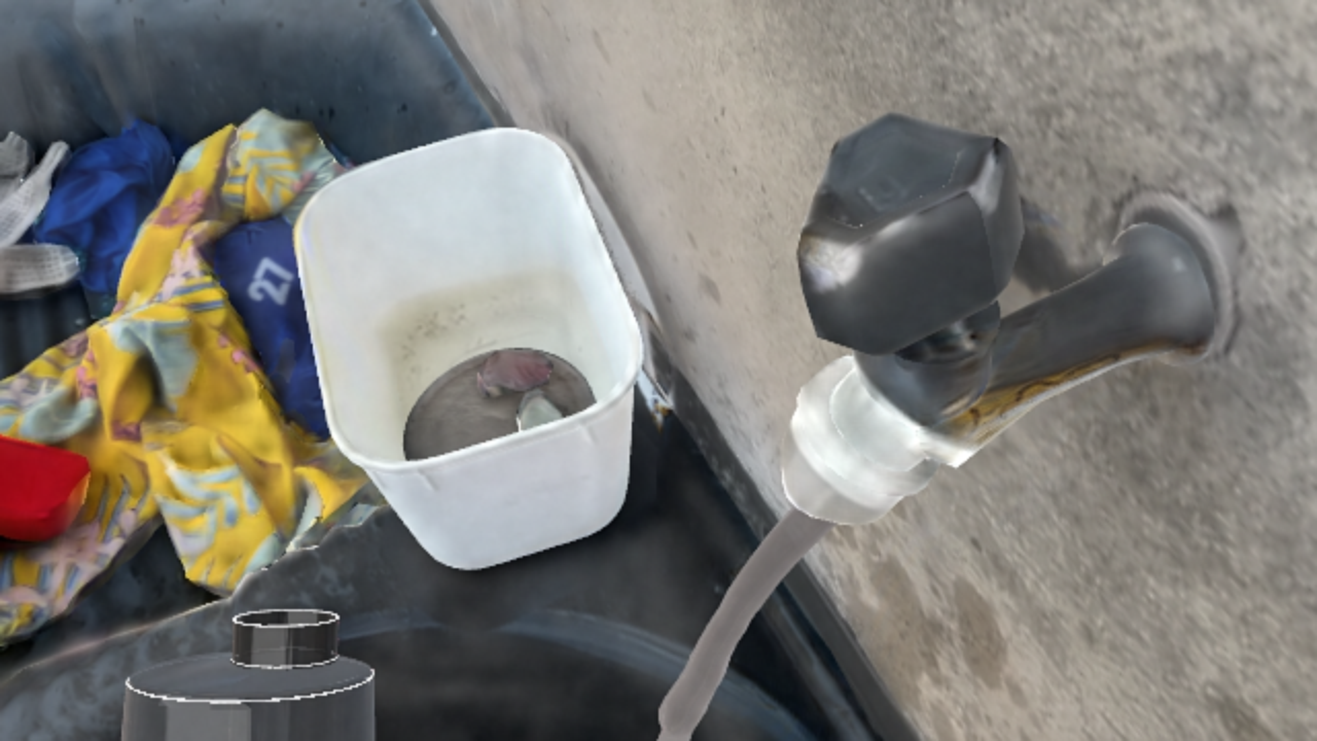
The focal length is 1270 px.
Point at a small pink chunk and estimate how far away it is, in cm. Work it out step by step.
Location: (503, 375)
Edges: (477, 374), (546, 374)
Apparent size = 546 − 477 = 69 px
True size ≈ 3.4 cm
Distance from the camera = focal length × true size ÷ apparent size = 1270 × 3.4 ÷ 69 = 62.6 cm
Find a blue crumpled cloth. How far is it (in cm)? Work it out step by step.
Location: (105, 186)
Edges: (51, 189), (139, 229)
Apparent size = √((139 − 51)² + (229 − 189)²) = 97 px
True size ≈ 6.4 cm
Distance from the camera = focal length × true size ÷ apparent size = 1270 × 6.4 ÷ 97 = 83.8 cm
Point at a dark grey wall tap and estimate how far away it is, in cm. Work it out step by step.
Location: (1159, 305)
Edges: (843, 437), (1203, 276)
Apparent size = √((1203 − 843)² + (437 − 276)²) = 394 px
True size ≈ 6.2 cm
Distance from the camera = focal length × true size ÷ apparent size = 1270 × 6.2 ÷ 394 = 20.0 cm
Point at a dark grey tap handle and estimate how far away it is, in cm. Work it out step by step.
Location: (898, 276)
Edges: (874, 355), (945, 125)
Apparent size = √((945 − 874)² + (355 − 125)²) = 241 px
True size ≈ 3.2 cm
Distance from the camera = focal length × true size ÷ apparent size = 1270 × 3.2 ÷ 241 = 16.9 cm
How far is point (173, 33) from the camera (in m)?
0.86
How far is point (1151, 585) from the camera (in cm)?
25.5
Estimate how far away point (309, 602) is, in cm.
58.1
